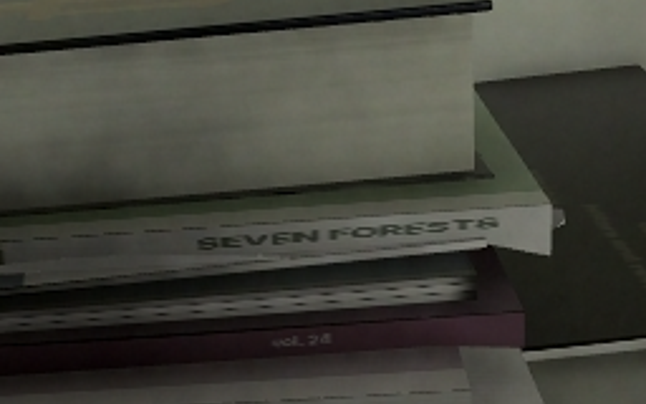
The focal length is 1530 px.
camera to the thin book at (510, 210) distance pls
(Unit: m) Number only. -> 0.325
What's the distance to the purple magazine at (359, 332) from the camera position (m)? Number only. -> 0.309
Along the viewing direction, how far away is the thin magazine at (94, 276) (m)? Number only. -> 0.317
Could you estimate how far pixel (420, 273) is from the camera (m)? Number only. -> 0.316
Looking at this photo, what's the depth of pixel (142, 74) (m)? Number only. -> 0.331
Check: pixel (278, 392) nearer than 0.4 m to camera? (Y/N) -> Y
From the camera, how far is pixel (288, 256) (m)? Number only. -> 0.321
